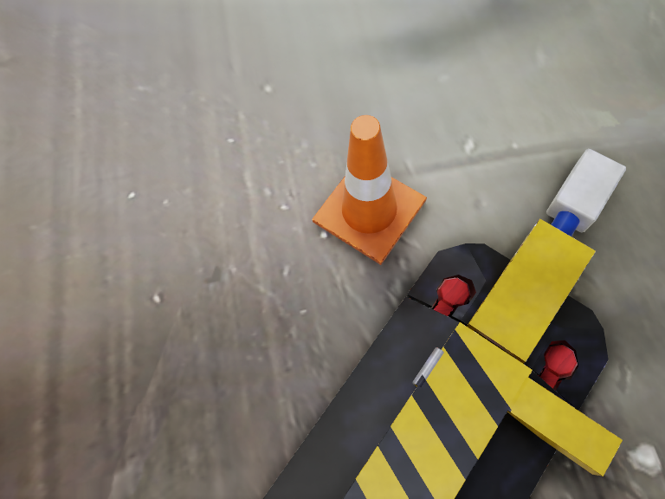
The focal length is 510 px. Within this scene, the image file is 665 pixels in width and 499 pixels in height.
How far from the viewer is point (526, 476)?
20.8 centimetres

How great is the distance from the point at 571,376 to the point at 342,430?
0.10 metres

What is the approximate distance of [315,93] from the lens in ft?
0.96

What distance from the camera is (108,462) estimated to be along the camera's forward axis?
0.758 feet

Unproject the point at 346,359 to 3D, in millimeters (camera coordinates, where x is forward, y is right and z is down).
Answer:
(238, 7, 51)

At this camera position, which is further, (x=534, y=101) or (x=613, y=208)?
(x=534, y=101)

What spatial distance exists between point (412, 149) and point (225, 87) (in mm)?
116

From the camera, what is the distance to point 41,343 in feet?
0.83

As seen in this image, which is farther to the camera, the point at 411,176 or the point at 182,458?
the point at 411,176

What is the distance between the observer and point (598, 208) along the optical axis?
0.23m

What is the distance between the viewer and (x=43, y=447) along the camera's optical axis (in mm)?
236

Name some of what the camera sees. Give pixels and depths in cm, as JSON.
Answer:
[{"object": "cone", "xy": [368, 217], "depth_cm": 23.9}]

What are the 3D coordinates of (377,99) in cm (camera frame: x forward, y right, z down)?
(28.6, 2.6, -8.4)

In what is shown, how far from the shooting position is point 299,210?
0.874ft

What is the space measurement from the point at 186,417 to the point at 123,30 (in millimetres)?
241

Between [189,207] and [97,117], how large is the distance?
0.09 m

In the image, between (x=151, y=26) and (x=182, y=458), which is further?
(x=151, y=26)

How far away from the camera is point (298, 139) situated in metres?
0.28
